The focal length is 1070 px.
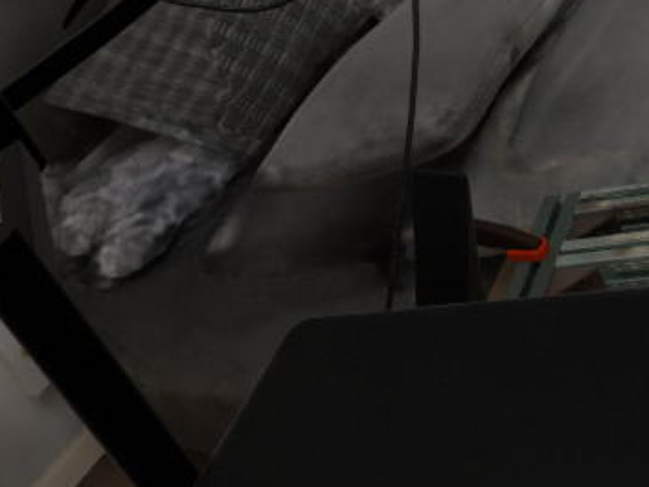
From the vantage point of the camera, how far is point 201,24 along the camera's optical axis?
2.085 m

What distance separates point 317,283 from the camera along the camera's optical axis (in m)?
1.776

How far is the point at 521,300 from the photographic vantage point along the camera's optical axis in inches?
24.57

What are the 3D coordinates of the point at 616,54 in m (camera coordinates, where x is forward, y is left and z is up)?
(1.544, -0.417, 0.272)

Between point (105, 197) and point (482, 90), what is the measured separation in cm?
104.7

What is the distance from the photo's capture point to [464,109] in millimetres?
1431

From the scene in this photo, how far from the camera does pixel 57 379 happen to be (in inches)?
23.65

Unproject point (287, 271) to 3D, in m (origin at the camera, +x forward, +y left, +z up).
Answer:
(1.840, 0.064, -0.046)

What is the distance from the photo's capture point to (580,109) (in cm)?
147.4

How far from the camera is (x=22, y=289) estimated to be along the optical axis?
570mm

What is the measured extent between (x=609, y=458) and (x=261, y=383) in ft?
0.793

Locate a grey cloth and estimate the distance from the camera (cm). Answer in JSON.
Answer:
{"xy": [111, 206], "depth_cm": 220.1}

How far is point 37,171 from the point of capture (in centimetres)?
81.5

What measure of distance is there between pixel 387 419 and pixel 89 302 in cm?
162.8

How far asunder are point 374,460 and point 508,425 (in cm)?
7.2
